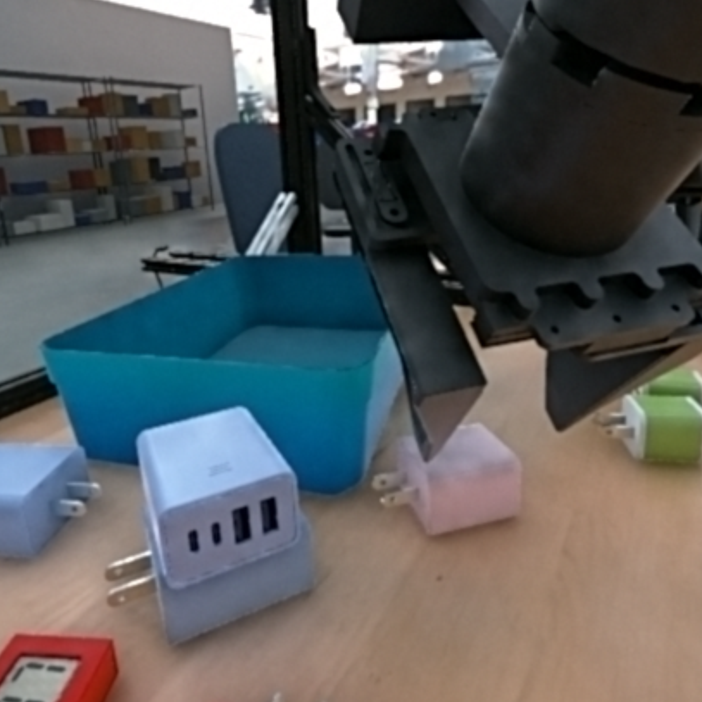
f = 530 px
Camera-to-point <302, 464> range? 25.6 centimeters
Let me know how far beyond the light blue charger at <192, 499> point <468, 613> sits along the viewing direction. 3.5 centimeters
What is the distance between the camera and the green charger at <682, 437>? 27.4 centimeters
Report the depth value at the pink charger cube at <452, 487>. 23.0 centimeters
